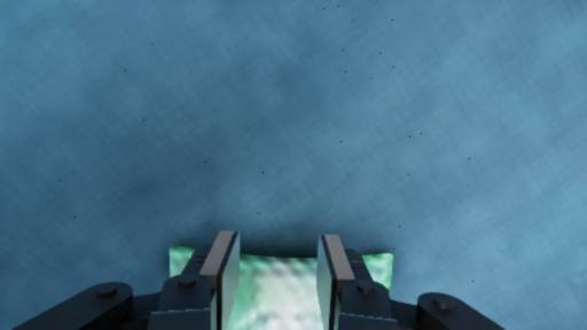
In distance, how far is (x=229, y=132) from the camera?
171 mm

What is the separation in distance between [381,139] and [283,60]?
51 mm

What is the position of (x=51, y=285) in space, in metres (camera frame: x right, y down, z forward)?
(-0.109, 0.054, 0.190)

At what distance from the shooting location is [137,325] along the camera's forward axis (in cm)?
10.1

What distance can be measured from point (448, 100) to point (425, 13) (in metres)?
0.035

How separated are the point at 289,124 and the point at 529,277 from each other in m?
0.129

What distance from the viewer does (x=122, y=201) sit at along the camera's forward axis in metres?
0.179

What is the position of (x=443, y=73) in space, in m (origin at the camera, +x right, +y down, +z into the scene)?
(0.059, -0.036, 0.166)

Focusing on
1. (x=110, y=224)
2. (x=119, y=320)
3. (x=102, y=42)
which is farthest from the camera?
(x=110, y=224)

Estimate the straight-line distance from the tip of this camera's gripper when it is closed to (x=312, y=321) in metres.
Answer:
0.050

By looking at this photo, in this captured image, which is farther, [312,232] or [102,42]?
[312,232]

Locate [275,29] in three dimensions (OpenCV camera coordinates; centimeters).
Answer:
(-0.7, -5.2, 16.1)

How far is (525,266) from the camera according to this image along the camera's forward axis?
188mm

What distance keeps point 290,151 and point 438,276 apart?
88 mm

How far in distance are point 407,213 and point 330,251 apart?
0.194 ft

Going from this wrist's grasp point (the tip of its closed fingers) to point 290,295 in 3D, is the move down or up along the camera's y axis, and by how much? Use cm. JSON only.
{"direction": "down", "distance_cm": 2.1}

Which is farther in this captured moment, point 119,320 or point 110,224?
point 110,224

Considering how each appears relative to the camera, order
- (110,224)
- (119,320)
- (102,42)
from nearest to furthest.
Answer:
1. (119,320)
2. (102,42)
3. (110,224)

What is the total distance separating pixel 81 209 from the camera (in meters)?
0.180

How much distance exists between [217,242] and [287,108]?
2.40 inches

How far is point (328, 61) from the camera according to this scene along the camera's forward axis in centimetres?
16.4

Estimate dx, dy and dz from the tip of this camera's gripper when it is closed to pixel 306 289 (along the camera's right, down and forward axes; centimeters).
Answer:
(1.1, 1.8, 3.3)

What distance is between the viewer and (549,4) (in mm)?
159

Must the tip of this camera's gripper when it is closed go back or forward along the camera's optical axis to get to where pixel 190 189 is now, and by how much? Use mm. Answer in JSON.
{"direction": "forward", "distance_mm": 29}

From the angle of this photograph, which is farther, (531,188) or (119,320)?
(531,188)

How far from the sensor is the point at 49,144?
17.3cm

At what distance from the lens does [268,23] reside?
0.526ft
